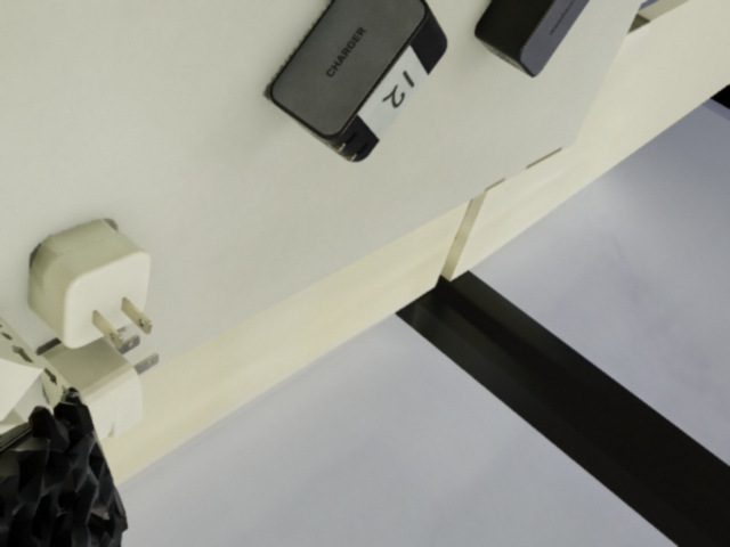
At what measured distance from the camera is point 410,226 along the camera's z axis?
1.783 feet

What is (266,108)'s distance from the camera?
35.9 centimetres

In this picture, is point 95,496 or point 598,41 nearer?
point 95,496

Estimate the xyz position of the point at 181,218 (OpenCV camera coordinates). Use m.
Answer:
(-0.076, -0.023, 0.361)

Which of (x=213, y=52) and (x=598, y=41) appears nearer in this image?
(x=213, y=52)

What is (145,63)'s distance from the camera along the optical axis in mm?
293

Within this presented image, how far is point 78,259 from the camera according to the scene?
0.30 metres

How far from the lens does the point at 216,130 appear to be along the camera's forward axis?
343mm

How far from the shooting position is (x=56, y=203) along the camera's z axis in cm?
30.1

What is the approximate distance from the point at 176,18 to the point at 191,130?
1.99 inches

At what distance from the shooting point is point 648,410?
892 millimetres

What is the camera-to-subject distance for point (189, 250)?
1.243ft

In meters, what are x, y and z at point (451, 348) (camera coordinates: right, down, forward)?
(0.092, 0.079, 0.927)

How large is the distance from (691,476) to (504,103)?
480 millimetres

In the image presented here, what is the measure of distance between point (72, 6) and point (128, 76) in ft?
0.12

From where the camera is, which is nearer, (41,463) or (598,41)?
(41,463)

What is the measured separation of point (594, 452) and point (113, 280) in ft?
2.10
